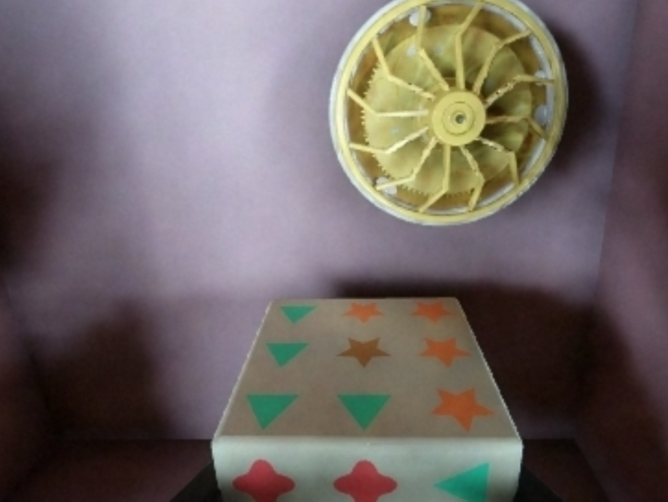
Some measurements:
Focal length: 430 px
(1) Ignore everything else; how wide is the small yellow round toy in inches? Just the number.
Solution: 1.9
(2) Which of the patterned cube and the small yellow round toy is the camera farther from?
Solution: small yellow round toy
